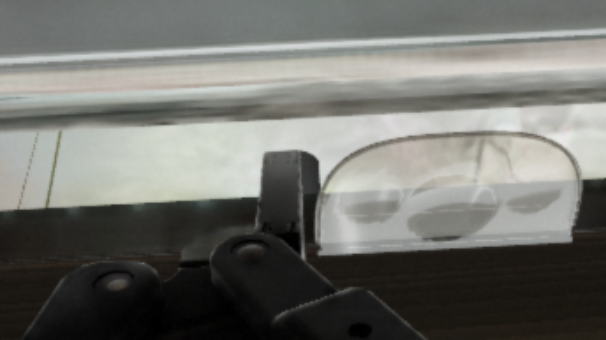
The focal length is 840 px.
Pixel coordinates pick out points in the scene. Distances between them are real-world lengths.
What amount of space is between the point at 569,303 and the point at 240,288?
0.087 metres

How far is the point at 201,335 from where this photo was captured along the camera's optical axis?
11.6cm

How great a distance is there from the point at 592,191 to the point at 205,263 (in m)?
0.094

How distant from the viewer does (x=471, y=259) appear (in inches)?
6.87

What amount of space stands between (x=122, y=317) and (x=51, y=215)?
0.082 m

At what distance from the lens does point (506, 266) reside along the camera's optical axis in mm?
175

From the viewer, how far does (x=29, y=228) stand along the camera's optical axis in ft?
0.594

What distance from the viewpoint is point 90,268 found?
119 millimetres

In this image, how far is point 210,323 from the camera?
0.116m

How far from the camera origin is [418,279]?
17.4 cm

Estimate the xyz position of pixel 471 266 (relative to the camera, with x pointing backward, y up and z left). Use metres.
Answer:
(-0.174, -0.020, -0.035)

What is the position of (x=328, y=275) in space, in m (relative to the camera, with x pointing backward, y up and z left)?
(-0.173, -0.022, -0.005)

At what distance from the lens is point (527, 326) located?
0.167 metres

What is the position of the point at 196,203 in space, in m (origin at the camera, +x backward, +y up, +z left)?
(-0.183, -0.007, 0.023)

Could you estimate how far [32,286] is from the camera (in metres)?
0.174
